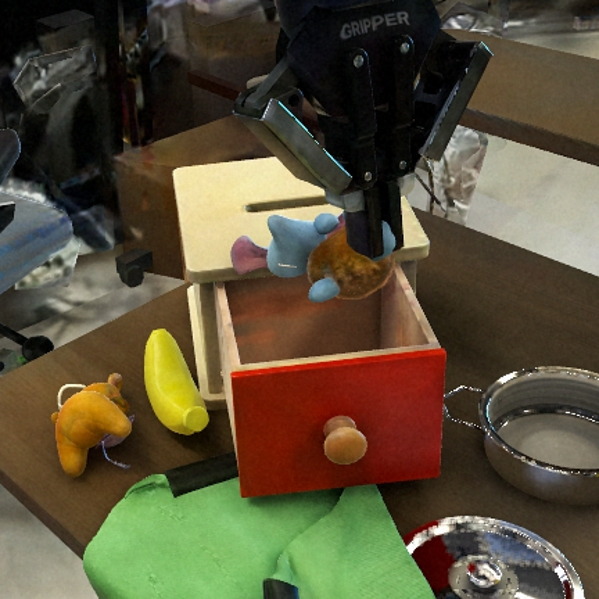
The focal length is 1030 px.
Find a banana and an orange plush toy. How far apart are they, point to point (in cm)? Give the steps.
Banana: at (179, 415), depth ≈ 63.8 cm
Orange plush toy: at (75, 436), depth ≈ 63.1 cm
Difference across the image ≈ 6.5 cm
Depth difference = 63.8 - 63.1 = 0.7 cm
Distance = √(difference across the image² + depth difference²) = √(6.5² + 0.7²) = 6.5 cm
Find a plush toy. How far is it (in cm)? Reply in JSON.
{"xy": [283, 259], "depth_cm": 56.3}
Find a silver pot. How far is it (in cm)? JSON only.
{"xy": [581, 459], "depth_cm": 61.0}
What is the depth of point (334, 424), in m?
0.56
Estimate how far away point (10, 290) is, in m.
2.20
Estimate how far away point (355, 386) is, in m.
0.56
